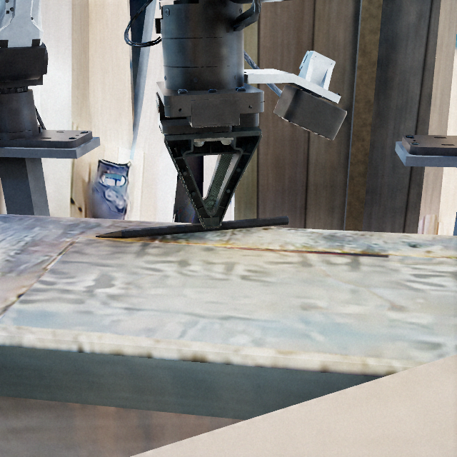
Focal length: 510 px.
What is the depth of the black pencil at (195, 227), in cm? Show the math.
Actual size ≈ 15.6 cm
Endpoints: (95, 236), (289, 220)
Apparent size = √((289 - 95)² + (236 - 220)²) = 195 px
Distance from the camera = focal length · actual size / apparent size = 510 · 15.6 / 195 = 40.8 cm
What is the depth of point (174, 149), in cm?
35.9
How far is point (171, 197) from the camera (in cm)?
145.6
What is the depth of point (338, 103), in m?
2.019
